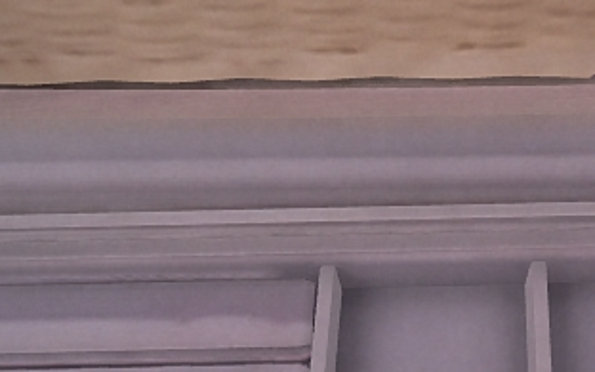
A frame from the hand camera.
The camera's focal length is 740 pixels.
Q: Report the depth value at the surface at [470, 304]. Use cm.
A: ~19.4cm
Q: What is the direct line distance between the surface at [553, 197] and the surface at [130, 323] (cm)?
A: ~11.0cm
Q: Estimate how far the surface at [25, 163] lies from the surface at [279, 279] in the physical scene. Use cm.
A: ~6.8cm
Q: Give the depth of the surface at [567, 340] relative to the camera. Use cm.
A: ~18.4cm
Q: Range to the surface at [553, 197] (cm)?
A: ~18.1cm
Q: How far from the camera would you say the surface at [279, 279] is (cm)?
A: ~20.0cm
